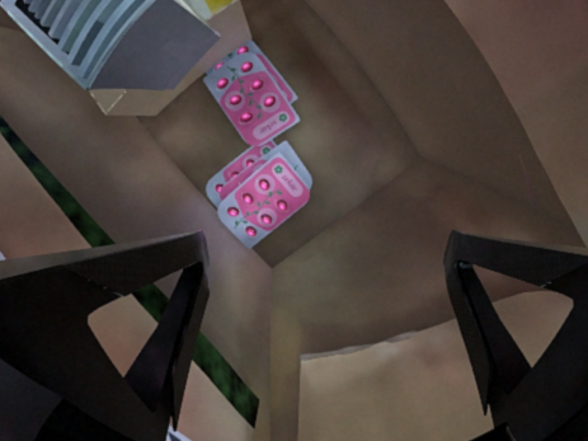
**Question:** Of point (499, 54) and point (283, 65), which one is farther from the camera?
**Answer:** Point (283, 65) is the more distant one.

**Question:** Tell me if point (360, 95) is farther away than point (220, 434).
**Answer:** yes

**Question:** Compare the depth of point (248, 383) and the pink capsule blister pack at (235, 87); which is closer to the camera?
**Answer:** Point (248, 383) is the nearer one.

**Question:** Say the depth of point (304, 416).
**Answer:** Somewhere near 0.119 m.

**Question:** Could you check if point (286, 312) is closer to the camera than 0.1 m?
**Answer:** no

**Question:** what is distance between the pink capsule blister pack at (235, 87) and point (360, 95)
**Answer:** Straight line: 0.163 m.

